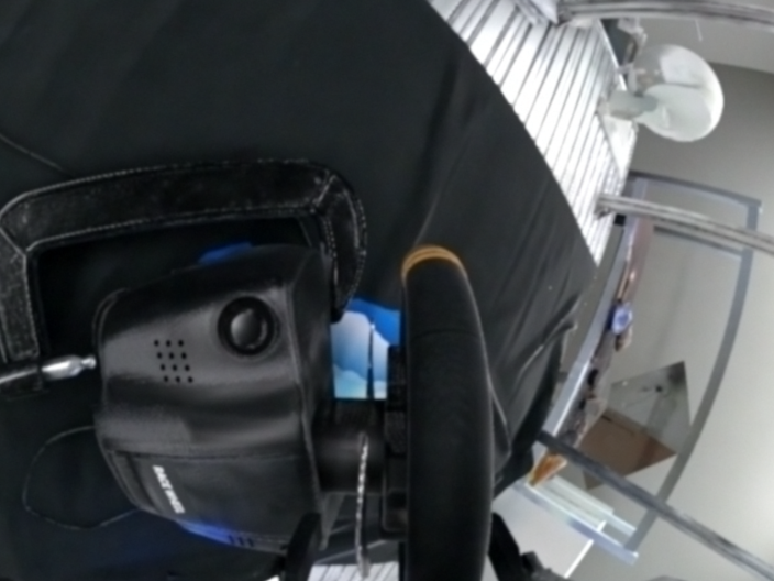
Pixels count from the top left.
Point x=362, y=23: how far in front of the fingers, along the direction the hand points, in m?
0.09
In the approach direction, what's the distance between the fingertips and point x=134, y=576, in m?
0.11
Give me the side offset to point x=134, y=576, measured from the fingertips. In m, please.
left by 0.30
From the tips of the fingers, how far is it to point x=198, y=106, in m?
0.32
